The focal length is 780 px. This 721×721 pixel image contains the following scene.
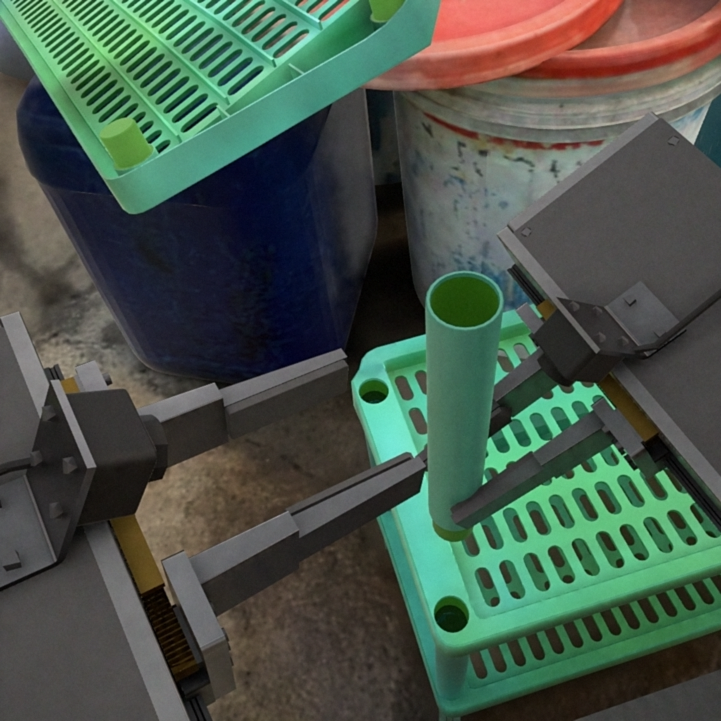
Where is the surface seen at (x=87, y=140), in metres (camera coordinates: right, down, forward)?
(-0.175, -0.141, 0.497)

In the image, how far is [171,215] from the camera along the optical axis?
63.4cm

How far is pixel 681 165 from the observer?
314 mm

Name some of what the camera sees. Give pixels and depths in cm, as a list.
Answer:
- green leg [469,346]: 23.1 cm
- green tray [122,151]: 39.8 cm

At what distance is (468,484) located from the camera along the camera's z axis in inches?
12.25

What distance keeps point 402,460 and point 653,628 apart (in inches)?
19.12

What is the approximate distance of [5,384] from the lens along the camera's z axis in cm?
22.0

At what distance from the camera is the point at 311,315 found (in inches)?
29.40

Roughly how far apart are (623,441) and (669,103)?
14.82 inches

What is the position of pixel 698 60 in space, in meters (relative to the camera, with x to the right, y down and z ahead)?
(0.242, -0.215, 0.557)

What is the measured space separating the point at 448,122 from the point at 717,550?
371mm

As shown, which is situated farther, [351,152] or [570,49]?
[351,152]

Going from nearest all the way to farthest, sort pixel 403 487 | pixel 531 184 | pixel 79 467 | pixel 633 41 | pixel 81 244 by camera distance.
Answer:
pixel 79 467, pixel 403 487, pixel 633 41, pixel 531 184, pixel 81 244

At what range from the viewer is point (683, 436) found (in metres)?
0.278

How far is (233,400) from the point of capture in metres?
0.239

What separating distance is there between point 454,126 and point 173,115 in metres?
0.248

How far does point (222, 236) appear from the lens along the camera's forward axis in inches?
25.19

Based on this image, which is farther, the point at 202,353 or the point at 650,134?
the point at 202,353
